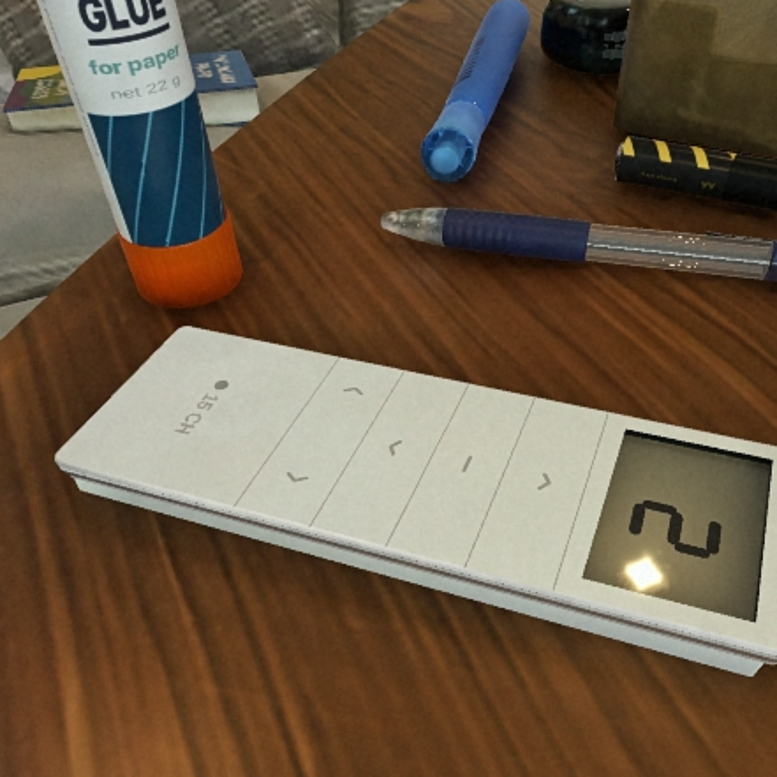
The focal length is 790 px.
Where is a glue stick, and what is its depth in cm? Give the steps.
Position in the image: (184, 254)
Opposite edges: (87, 142), (198, 103)
Apparent size = √((198 - 87)² + (142 - 103)²) = 118 px
Actual size ≈ 2.6 cm
Distance from the camera = focal length × actual size / apparent size = 790 × 2.6 / 118 = 17.4 cm
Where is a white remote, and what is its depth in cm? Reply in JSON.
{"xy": [316, 443], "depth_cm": 14.4}
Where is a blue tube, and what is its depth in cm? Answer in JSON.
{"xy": [494, 32], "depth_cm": 28.2}
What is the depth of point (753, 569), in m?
0.12
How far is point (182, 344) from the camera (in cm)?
16.5
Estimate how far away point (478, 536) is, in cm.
12.8
